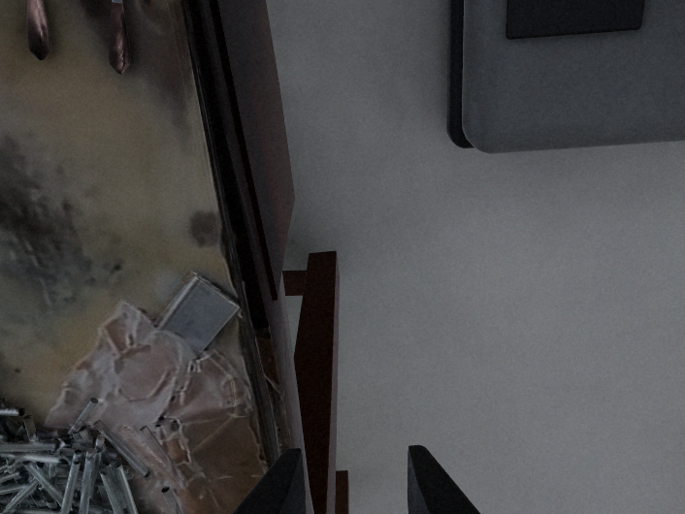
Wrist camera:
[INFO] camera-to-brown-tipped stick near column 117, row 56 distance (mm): 182
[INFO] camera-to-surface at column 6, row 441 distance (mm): 231
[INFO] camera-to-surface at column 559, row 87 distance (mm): 699
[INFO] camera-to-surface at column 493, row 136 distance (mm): 724
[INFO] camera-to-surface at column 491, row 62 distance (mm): 693
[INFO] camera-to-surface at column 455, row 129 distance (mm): 812
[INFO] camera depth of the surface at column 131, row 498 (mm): 248
